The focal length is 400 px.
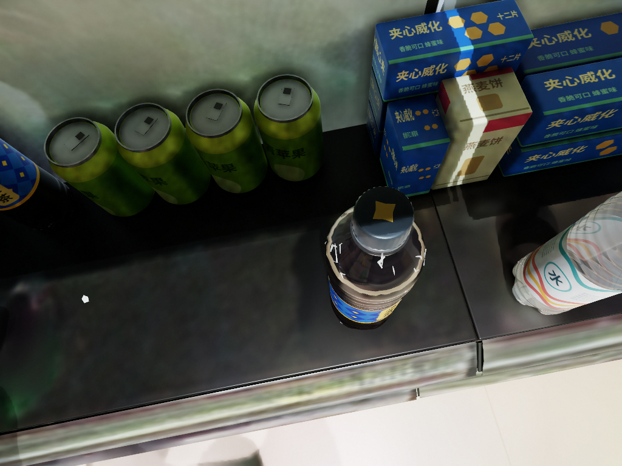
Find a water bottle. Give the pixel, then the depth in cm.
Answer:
(585, 272), 28.8 cm

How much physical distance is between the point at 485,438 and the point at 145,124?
3.164ft

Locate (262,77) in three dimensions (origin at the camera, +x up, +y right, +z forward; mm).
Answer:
(154, -48, 394)

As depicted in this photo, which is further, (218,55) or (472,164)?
(472,164)

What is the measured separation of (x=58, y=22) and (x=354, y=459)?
96.4cm

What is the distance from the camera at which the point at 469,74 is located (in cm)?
36.7

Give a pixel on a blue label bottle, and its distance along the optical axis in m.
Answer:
(31, 205), 0.417 m

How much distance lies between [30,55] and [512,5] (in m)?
0.412

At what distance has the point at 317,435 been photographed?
0.942 metres

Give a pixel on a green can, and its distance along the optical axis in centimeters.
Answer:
[296,101], 37.7 centimeters

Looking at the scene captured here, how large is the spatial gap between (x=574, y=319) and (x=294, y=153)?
0.326 meters

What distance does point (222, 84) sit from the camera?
393 mm

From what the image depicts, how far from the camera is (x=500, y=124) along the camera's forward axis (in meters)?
0.353

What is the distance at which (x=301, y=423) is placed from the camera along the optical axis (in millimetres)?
954

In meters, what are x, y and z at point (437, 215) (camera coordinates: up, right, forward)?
(0.020, 0.143, 0.451)

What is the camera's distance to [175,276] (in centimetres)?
44.3

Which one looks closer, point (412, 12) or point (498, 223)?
point (412, 12)

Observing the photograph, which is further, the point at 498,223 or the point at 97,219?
the point at 97,219

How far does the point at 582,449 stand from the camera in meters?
0.894

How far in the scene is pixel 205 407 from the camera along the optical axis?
0.401 m
